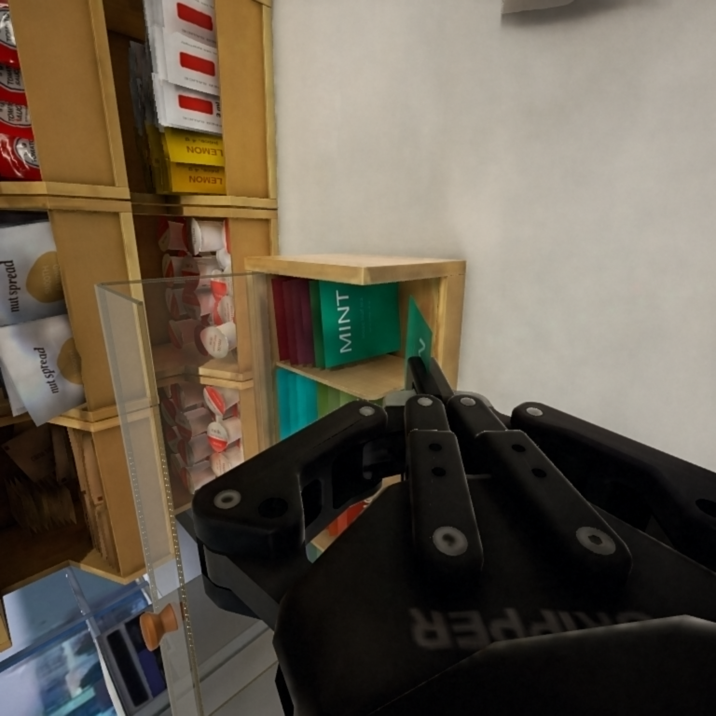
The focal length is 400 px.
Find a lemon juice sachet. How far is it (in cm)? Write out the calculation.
Pixel: (199, 173)
Endpoints: (197, 191), (198, 164)
Apparent span = √((198 - 197)² + (191 - 164)²) = 27 px
Physical span ≈ 2.3 cm
Distance from the camera = focal length · physical span / apparent span = 400 · 2.3 / 27 = 34.1 cm
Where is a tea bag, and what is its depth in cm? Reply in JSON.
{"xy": [419, 342], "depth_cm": 16.3}
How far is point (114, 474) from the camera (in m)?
0.341
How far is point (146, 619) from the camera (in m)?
0.201
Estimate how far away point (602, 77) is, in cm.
19.4
